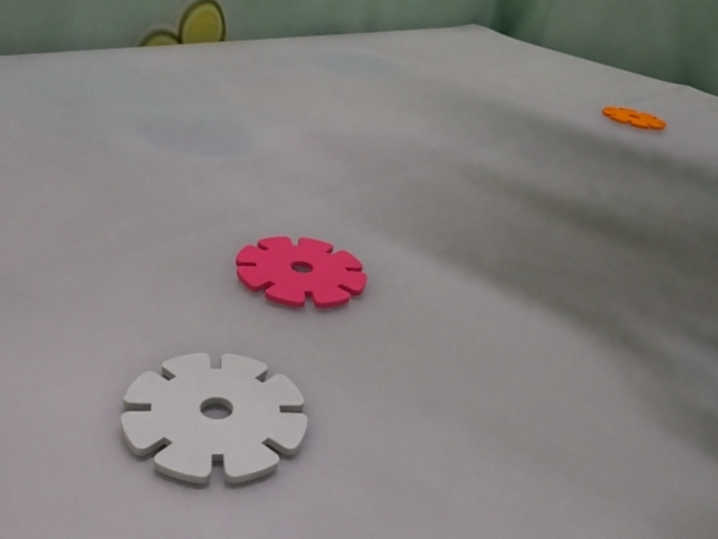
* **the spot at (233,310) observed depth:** 5.9 inches
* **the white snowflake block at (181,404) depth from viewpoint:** 4.6 inches
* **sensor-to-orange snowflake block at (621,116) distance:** 14.4 inches
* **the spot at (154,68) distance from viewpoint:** 12.2 inches
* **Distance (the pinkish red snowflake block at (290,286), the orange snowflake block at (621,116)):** 10.6 inches
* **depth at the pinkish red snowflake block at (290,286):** 6.2 inches
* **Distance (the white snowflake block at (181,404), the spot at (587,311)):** 4.3 inches
